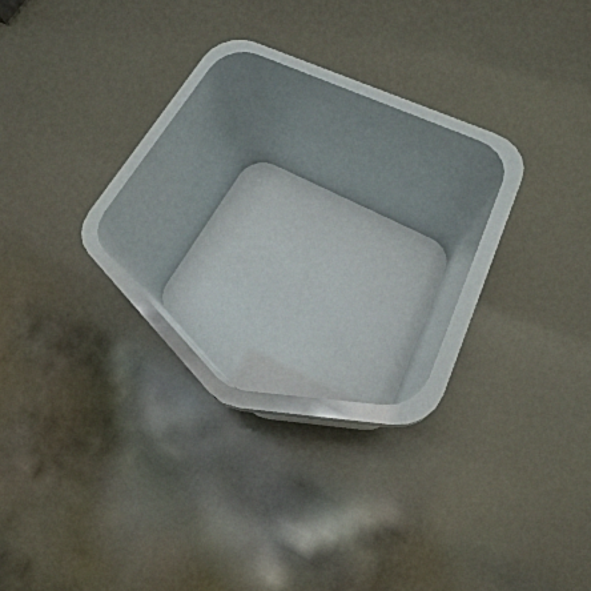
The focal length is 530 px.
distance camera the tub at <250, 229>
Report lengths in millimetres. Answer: 263
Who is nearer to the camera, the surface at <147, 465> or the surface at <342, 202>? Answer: surface at <147, 465>
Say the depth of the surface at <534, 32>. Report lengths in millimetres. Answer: 304
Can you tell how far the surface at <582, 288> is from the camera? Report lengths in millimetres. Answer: 248
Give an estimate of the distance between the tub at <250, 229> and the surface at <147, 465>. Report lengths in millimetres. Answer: 121
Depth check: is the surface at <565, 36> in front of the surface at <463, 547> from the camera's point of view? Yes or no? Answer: No
